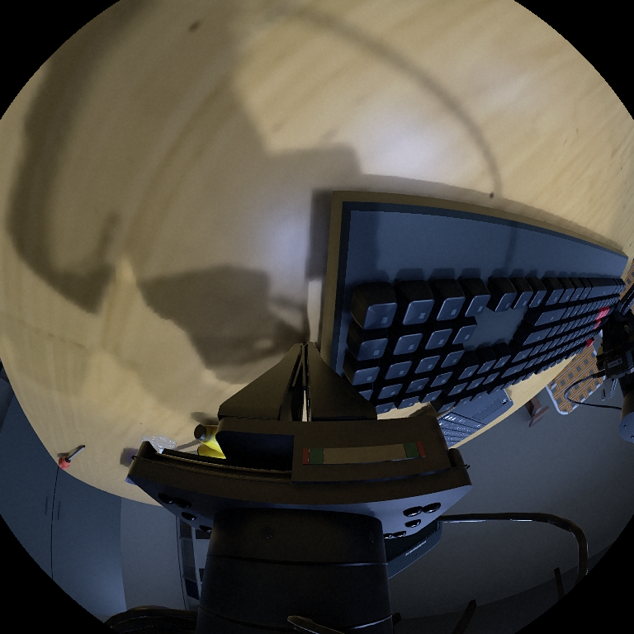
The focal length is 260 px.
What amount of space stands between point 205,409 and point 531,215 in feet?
0.952

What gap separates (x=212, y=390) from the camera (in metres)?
0.179

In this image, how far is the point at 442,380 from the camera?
0.497 ft

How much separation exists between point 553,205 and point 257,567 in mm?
239

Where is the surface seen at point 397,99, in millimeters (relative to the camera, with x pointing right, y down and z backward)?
(32, -86, -73)

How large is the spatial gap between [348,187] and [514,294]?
107 mm

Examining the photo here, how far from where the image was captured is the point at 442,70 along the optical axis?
6.2 cm

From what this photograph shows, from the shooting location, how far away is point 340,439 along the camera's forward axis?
0.066 meters

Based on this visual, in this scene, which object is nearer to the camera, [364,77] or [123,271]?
[364,77]

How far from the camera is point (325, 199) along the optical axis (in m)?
0.100

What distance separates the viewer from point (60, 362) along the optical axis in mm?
129

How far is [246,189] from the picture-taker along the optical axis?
0.091 m

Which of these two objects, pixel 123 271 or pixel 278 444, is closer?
pixel 278 444

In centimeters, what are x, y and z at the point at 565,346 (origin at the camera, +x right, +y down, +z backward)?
(28.1, 3.3, -19.2)

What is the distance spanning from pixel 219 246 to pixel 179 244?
1.9cm

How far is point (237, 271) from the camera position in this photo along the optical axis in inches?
4.57
